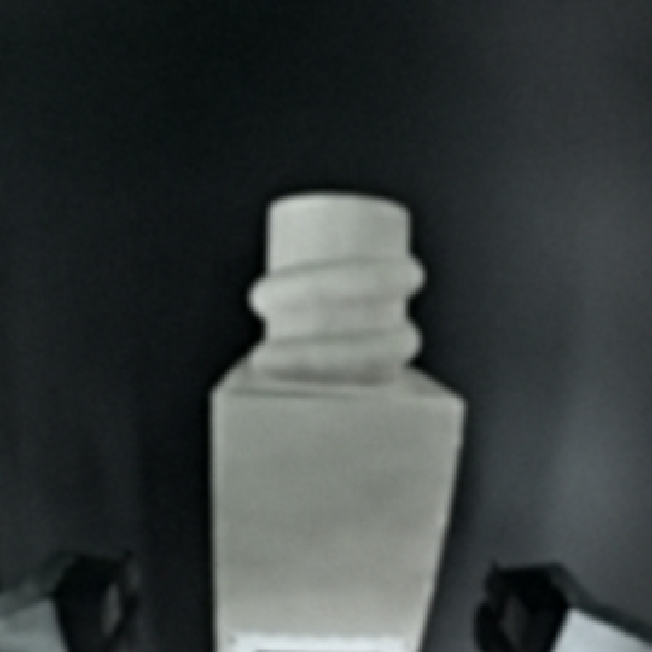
- How much further away from here is point 84,108 than point 401,630?
A: 1.3 cm
B: 2.4 cm
C: 0.7 cm
D: 4.3 cm
- B
- Estimate depth: point 267,64.
A: 8.3 cm
B: 11.8 cm
- A
- What depth would a depth sensor at the camera report for point 198,603?
A: 24.6 cm
B: 41.1 cm
C: 14.7 cm
D: 8.8 cm
- D
- Report the point-to-point distance between point 586,584 and point 401,630.
A: 7.1 cm
B: 2.3 cm
C: 4.0 cm
- A
- Can you tell how far point 586,584 is from the camera?
A: 2.0 cm
B: 9.4 cm
C: 5.6 cm
D: 3.3 cm
- B
- How far is point 263,106 from where the picture was taken?
A: 14.5 cm
B: 8.4 cm
C: 4.8 cm
- B
- Estimate the distance that separates point 57,415 and point 198,603.
A: 5.3 cm
B: 9.1 cm
- A
